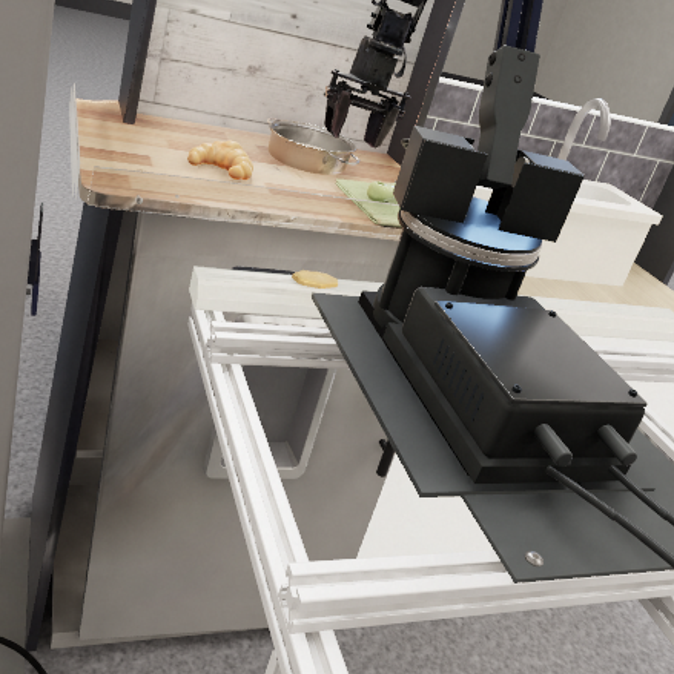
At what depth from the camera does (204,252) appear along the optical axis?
664 millimetres

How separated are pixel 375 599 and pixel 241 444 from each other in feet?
0.40

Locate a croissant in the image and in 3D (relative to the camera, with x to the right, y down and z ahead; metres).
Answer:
(237, 158), at (-0.095, -0.169, 0.690)

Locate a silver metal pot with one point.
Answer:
(294, 138)

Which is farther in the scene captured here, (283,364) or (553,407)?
(283,364)

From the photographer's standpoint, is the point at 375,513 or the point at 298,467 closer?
the point at 298,467

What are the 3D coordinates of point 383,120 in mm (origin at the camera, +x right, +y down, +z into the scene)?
(51, -239, 802)

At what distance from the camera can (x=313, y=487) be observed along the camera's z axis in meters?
0.87

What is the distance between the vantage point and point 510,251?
448 mm

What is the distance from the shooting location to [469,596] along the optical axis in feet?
1.12

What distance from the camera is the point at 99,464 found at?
1.09 meters

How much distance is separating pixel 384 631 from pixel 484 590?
0.78 metres

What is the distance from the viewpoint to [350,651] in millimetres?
1021

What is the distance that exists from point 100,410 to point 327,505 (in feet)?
0.94

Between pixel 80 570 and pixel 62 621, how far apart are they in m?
0.08

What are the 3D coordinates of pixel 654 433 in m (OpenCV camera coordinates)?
(0.228, 0.068, 0.546)

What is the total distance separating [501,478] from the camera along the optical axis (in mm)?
390

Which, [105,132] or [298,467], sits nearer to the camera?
[105,132]

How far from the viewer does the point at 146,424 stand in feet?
2.46
